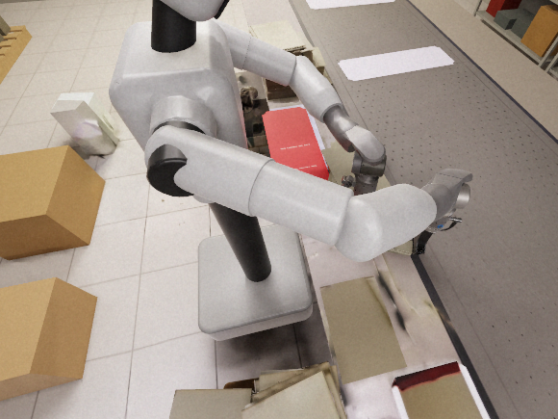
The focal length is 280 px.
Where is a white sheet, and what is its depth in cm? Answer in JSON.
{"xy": [390, 60], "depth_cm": 145.2}
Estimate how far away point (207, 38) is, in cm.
52.1
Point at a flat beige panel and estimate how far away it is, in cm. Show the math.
Location: (346, 311)
Edge pixels: (330, 336), (390, 319)
Apparent size = sqrt((390 - 330)^2 + (336 - 319)^2) = 62 px
True size ≈ 15.9 cm
Distance from the camera = focal length * true size / apparent size = 280 * 15.9 / 62 = 71.8 cm
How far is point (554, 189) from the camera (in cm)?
98.4
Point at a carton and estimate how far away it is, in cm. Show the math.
Location: (52, 328)
Edge pixels: (9, 286), (30, 392)
Apparent size = sqrt((30 - 9)^2 + (392 - 286)^2) = 108 px
True size ≈ 48.0 cm
Distance from the camera = focal length * true size / apparent size = 280 * 48.0 / 108 = 124.4 cm
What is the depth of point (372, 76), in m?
1.364
